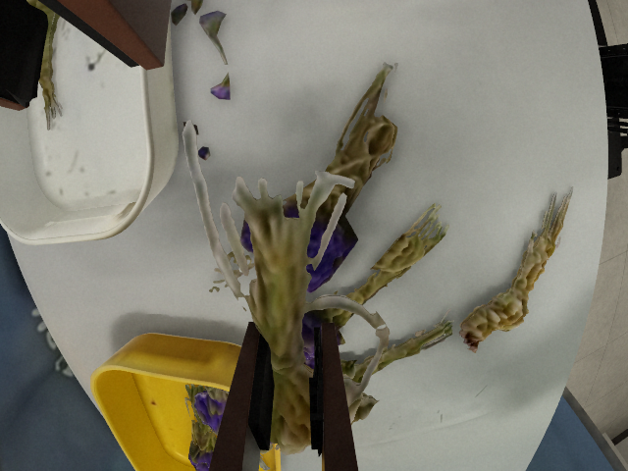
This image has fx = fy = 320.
the surface at (620, 200) camera range = 951 mm.
the loose purple floret at (221, 90) camera range = 183 mm.
the surface at (78, 435) camera range = 264 mm.
the surface at (621, 223) camera range = 985 mm.
the surface at (36, 2) camera range = 129 mm.
the surface at (316, 407) camera range = 80 mm.
distant one of the surface at (60, 377), the surface at (348, 450) = The surface at (60, 377).
3D dist the loose purple floret at (221, 90) to the surface at (621, 223) = 1650 mm.
